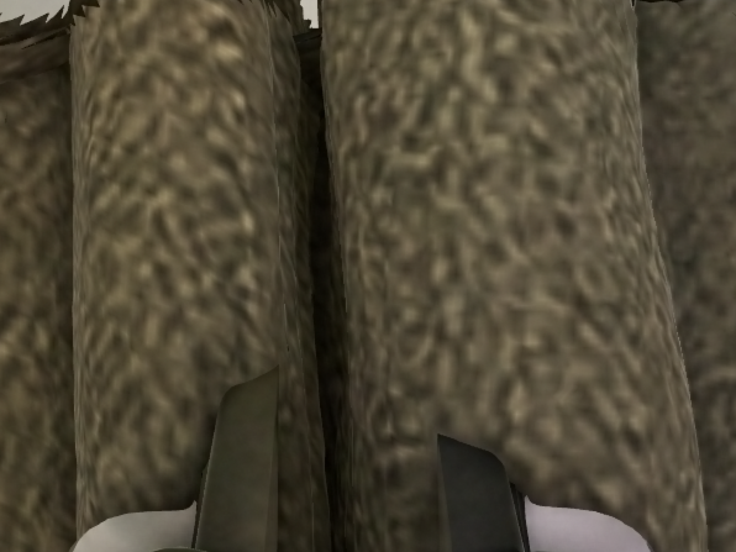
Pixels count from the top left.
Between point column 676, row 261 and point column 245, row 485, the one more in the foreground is point column 245, row 485.
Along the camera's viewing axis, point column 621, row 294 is 115 millimetres out.
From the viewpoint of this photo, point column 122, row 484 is 118 millimetres away.
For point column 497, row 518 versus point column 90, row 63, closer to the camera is point column 497, row 518.
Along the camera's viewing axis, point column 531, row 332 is 109 millimetres out.
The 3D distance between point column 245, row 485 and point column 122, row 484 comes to 22 millimetres.
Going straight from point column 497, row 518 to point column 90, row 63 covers 73 millimetres.
